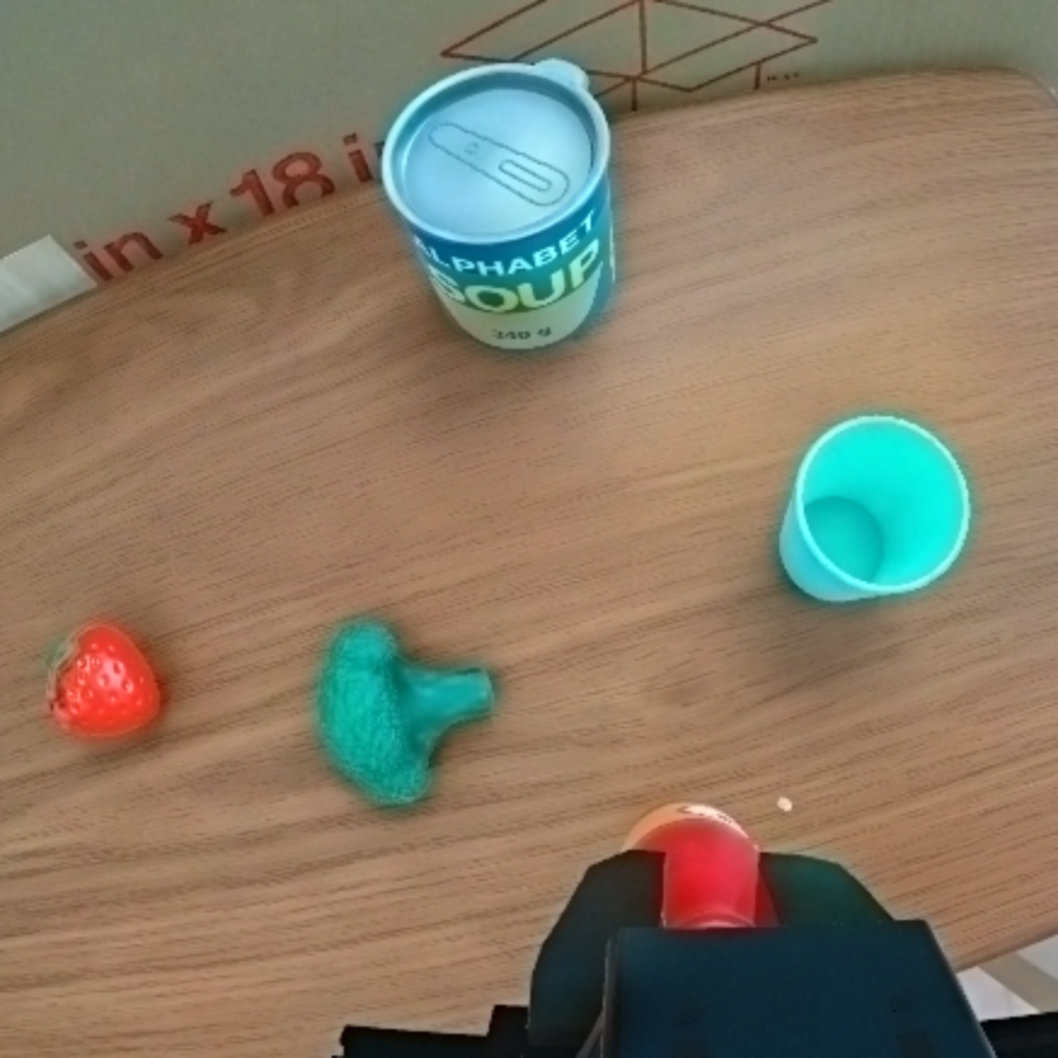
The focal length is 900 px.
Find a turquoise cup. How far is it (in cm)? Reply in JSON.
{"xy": [892, 538], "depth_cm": 28.7}
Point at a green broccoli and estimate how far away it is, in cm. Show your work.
Location: (381, 713)
Edge pixels: (329, 652), (435, 739)
Size in the image = sqrt((435 - 329)^2 + (739 - 652)^2) = 137 px
Real size ≈ 4.4 cm
Distance from the camera = focal length * real size / size in the image = 900 * 4.4 / 137 = 28.9 cm
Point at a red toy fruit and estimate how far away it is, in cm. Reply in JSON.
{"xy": [90, 676], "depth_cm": 25.4}
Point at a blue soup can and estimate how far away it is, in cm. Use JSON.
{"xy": [577, 274], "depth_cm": 26.5}
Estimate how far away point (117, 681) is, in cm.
26.1
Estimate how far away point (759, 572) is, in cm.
29.6
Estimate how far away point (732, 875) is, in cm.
15.0
